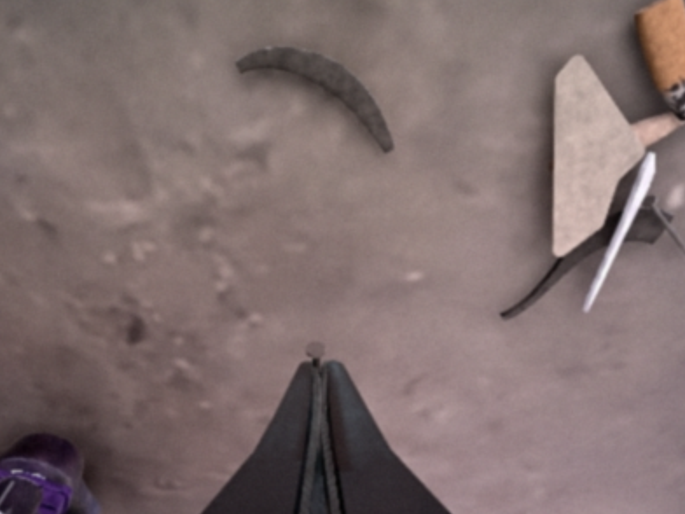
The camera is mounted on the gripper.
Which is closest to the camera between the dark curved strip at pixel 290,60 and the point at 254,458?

point at 254,458

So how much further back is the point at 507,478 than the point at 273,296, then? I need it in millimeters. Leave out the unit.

53

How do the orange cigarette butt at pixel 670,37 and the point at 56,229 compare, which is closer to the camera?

orange cigarette butt at pixel 670,37

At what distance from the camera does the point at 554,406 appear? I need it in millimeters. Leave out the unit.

186

